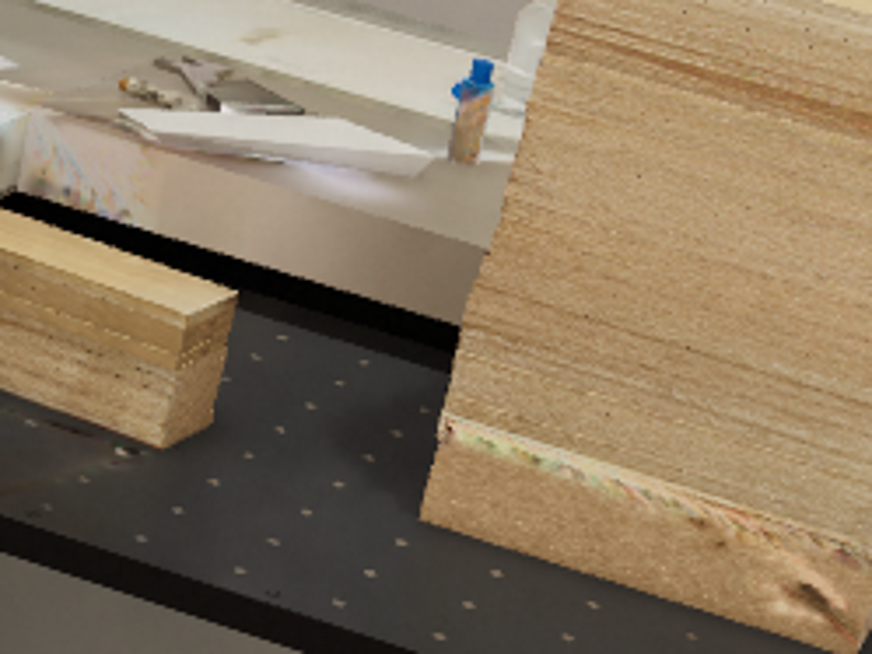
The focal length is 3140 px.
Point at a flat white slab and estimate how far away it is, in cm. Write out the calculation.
Position in the image: (271, 141)
Opposite edges: (116, 111), (436, 157)
Span in the image = √((436 - 116)² + (157 - 111)²) = 323 px
Real span ≈ 31.8 cm
Depth = focal length · real span / span in the image = 3140 · 31.8 / 323 = 309.1 cm
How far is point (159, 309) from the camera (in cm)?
257.7
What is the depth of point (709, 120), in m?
2.449
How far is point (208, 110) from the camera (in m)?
3.156
